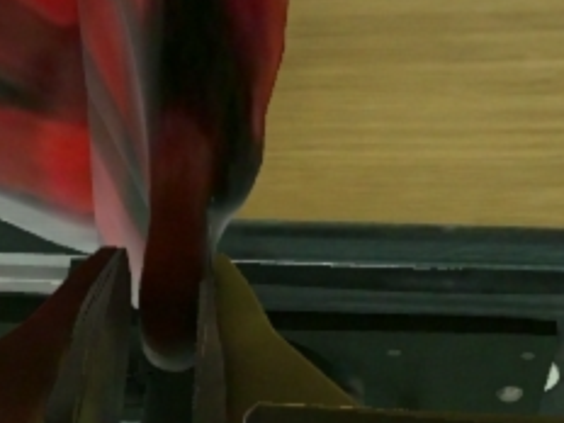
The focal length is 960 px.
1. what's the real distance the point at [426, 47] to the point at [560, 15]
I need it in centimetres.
~2.9 centimetres
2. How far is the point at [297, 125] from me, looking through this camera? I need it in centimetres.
It's roughly 24.6 centimetres from the lens.
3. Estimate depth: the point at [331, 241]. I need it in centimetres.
Roughly 28.5 centimetres.
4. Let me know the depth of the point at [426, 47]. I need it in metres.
Looks like 0.221 metres.
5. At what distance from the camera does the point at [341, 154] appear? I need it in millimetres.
Estimated at 254 millimetres.
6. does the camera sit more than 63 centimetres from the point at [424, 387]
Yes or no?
No
